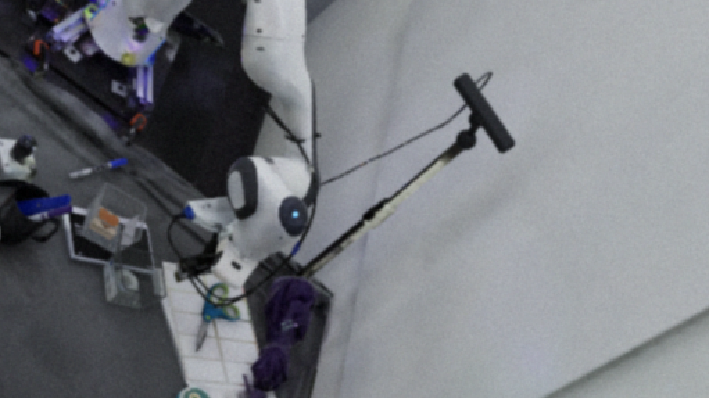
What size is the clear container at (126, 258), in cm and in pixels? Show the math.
Actual size ≈ 11.8 cm
Edges: (134, 248), (134, 309)
Apparent size = 309 - 248 = 61 px
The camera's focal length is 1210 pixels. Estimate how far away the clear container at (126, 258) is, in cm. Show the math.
Distance = focal length * actual size / apparent size = 1210 * 11.8 / 61 = 234.1 cm
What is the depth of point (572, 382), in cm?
190.7
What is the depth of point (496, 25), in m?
2.990
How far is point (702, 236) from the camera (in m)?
1.867
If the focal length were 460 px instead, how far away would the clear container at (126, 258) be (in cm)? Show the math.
Distance = focal length * actual size / apparent size = 460 * 11.8 / 61 = 89.0 cm
